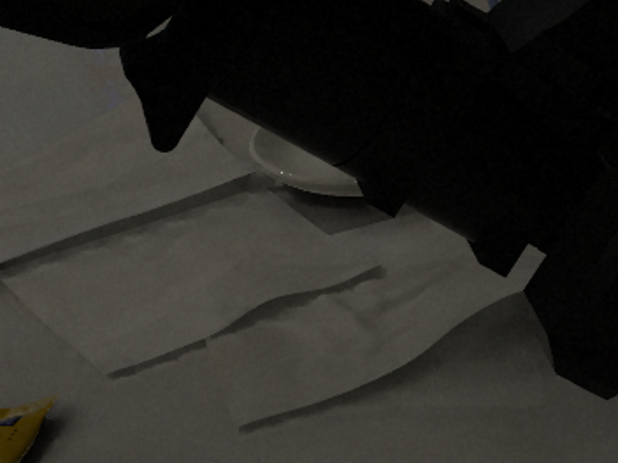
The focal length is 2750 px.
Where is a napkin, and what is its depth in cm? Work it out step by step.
Location: (208, 286)
Endpoints: (46, 324), (326, 234)
Size in pixels = √((326 − 46)² + (324 − 234)²) = 294 px
Real size ≈ 12.2 cm
Distance from the camera = focal length × real size / size in pixels = 2750 × 12.2 / 294 = 114.1 cm
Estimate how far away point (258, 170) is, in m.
1.21
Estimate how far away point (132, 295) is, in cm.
111.2
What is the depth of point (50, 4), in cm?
76.8
